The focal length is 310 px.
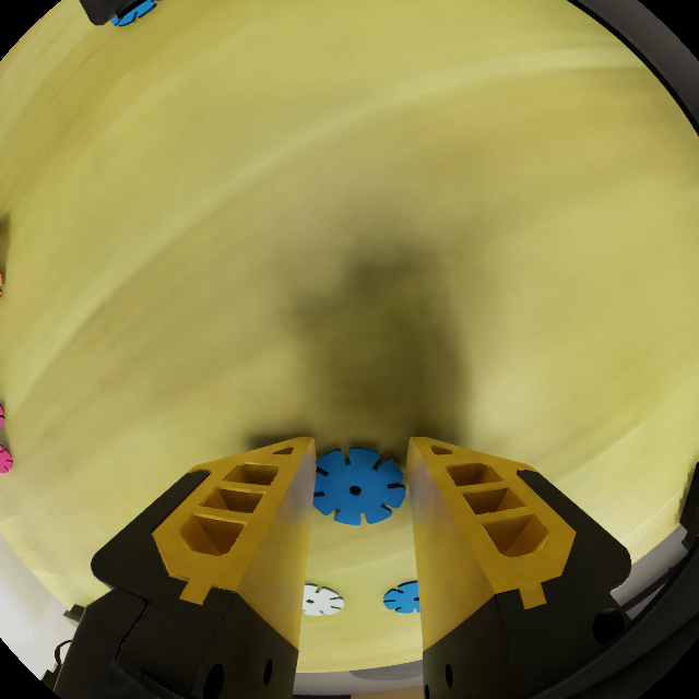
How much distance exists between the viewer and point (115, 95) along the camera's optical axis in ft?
0.22

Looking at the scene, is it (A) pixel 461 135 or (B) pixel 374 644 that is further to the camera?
(B) pixel 374 644

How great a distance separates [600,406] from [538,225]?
69mm

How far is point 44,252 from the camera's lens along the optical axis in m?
0.08

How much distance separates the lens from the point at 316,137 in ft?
0.24

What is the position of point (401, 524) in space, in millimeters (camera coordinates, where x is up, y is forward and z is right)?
(-65, 102, 19)

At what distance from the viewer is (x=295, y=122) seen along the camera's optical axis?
71 millimetres

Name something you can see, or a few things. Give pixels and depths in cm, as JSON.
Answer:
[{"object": "blue snowflake block", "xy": [363, 501], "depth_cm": 9.6}, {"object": "white snowflake block", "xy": [328, 602], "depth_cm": 11.6}]

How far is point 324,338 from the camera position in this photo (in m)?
0.09

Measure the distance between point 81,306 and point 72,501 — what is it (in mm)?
127

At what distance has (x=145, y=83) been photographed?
0.215 ft

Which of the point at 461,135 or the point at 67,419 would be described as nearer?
the point at 461,135

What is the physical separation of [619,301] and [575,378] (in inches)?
1.26

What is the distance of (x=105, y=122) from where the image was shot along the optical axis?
0.226 feet

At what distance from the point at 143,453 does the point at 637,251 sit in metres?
0.20

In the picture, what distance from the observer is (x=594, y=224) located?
7.3cm

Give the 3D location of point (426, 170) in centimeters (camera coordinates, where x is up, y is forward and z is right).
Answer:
(4.8, 7.3, 2.1)

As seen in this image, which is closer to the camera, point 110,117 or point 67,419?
point 110,117
